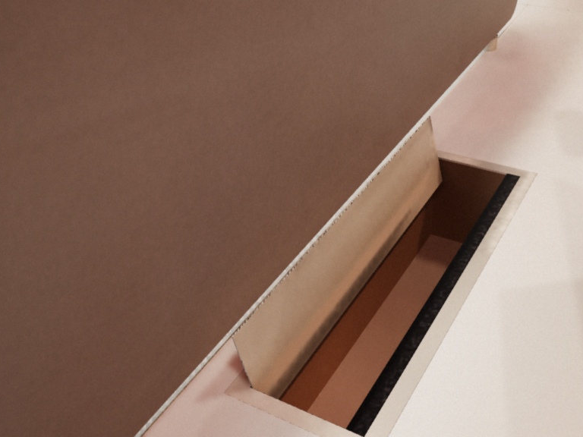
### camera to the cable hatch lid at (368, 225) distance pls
65.0 centimeters.

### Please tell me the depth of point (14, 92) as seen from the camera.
32.2 centimeters.

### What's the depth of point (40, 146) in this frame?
34.3 centimeters.

